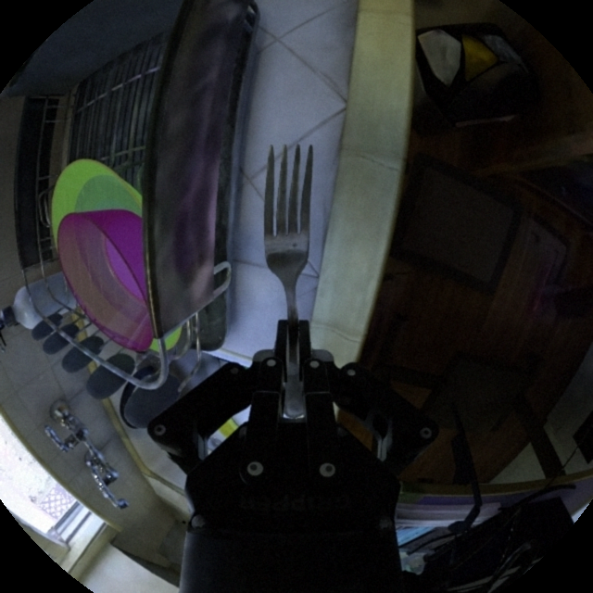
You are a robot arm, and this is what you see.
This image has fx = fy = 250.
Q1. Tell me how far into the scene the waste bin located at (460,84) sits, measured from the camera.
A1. 417mm.

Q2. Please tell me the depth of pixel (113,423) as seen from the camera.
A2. 523mm.

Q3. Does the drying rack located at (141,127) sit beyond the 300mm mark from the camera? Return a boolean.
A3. False

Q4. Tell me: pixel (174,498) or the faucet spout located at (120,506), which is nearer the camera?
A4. The faucet spout located at (120,506).

